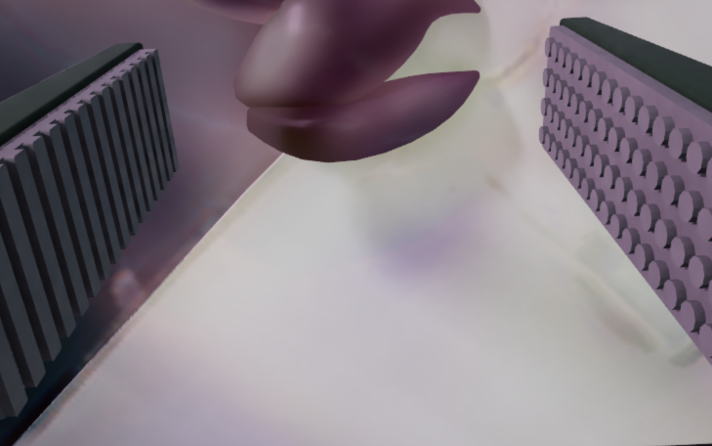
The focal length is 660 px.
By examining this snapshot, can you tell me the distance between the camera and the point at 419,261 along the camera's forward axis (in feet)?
0.51

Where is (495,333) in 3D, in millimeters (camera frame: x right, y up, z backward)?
(35, -28, -165)

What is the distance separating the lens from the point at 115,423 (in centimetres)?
17.8

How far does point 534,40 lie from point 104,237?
0.302 ft

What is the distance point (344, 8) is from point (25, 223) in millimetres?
72

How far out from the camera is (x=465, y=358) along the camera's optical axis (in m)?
0.17

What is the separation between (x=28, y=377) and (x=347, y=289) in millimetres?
98

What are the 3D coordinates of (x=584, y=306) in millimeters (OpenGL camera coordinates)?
(56, -21, -162)

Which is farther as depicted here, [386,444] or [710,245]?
[386,444]

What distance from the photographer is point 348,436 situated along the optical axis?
0.18 meters

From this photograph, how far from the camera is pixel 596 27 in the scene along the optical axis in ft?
0.34

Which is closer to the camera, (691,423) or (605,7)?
(605,7)

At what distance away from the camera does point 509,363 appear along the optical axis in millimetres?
170

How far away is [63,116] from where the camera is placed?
0.08 m

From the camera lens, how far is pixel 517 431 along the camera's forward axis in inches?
7.08

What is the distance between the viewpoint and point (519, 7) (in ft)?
0.43

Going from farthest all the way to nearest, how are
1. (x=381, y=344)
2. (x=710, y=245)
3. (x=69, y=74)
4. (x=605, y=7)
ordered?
(x=381, y=344)
(x=605, y=7)
(x=69, y=74)
(x=710, y=245)

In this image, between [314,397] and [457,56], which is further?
[314,397]

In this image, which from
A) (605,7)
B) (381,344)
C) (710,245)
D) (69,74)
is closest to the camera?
(710,245)

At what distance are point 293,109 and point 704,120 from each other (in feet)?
0.28

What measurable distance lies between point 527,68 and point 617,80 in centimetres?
5.4

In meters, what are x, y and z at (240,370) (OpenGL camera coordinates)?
(-0.030, -0.038, -0.170)

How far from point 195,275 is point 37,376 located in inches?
3.56
